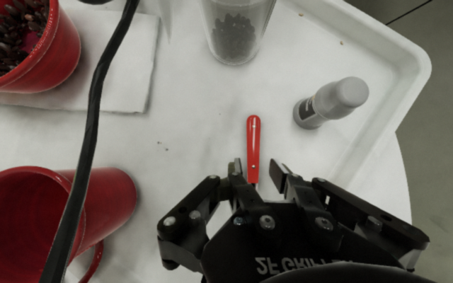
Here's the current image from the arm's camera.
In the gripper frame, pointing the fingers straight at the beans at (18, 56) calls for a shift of 293 mm left and 126 mm up.
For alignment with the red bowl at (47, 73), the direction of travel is left.
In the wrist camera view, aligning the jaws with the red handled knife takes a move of 2 mm right and 13 mm down.
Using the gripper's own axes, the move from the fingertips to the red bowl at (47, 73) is 236 mm left, 103 mm up and 22 mm forward.
